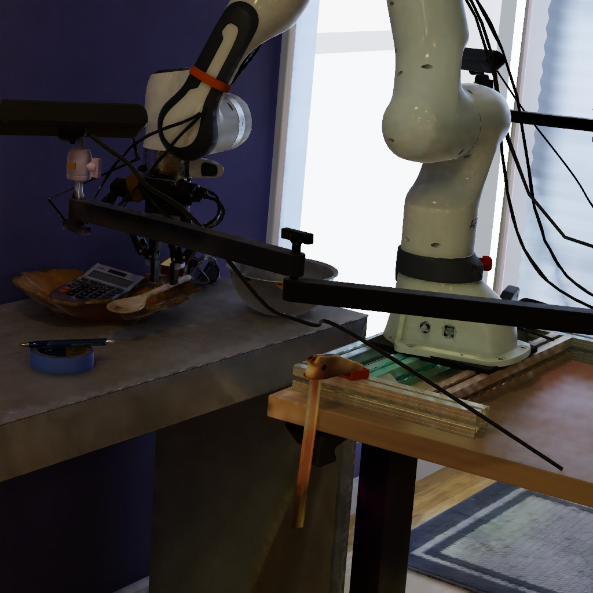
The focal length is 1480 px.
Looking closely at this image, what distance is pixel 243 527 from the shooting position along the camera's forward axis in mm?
2838

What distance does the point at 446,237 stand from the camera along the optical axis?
217.3cm

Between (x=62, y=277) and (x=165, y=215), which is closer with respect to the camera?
(x=165, y=215)

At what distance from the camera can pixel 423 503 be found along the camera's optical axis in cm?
379.9

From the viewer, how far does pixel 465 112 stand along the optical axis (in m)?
2.122

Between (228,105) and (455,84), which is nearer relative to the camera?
(455,84)

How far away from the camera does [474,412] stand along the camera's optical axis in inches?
73.39

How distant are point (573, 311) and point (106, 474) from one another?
1.637 metres

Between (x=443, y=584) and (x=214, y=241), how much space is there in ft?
6.552

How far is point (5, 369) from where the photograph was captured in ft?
7.183

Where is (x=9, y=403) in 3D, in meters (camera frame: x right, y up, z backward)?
(-0.396, -0.148, -2.047)

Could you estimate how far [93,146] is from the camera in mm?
2672

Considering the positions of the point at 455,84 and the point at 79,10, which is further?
the point at 79,10

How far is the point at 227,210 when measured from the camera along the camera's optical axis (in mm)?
3041

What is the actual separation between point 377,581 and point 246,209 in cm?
100.8

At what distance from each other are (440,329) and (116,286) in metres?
0.641

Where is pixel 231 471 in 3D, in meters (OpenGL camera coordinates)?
(-0.123, -0.335, -2.833)
